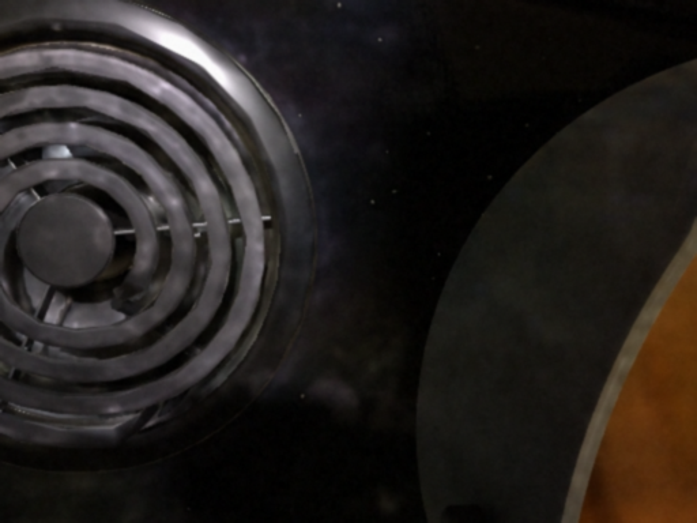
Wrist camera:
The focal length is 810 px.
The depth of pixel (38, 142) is 29.8 centimeters.
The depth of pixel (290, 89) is 31.2 centimeters.
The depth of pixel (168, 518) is 33.2 centimeters.
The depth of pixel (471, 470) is 16.9 centimeters.
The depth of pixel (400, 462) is 33.5 centimeters.
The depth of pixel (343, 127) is 31.5 centimeters.
